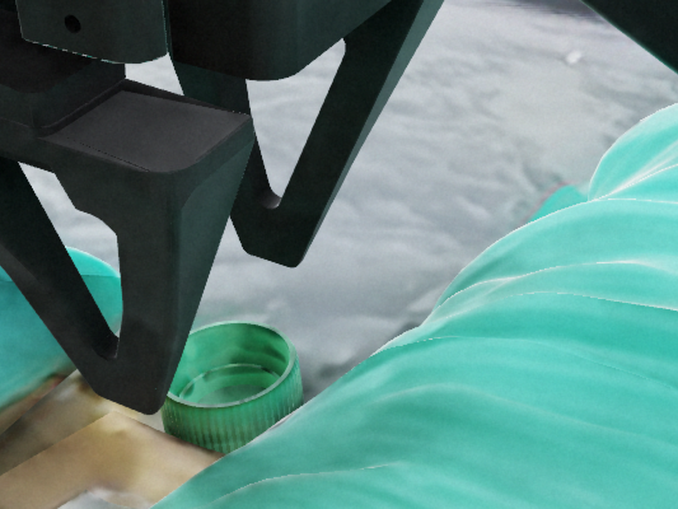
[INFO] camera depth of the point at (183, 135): 15cm
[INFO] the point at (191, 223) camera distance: 15cm
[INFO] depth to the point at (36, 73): 15cm
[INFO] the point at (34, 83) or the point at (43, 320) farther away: The point at (43, 320)
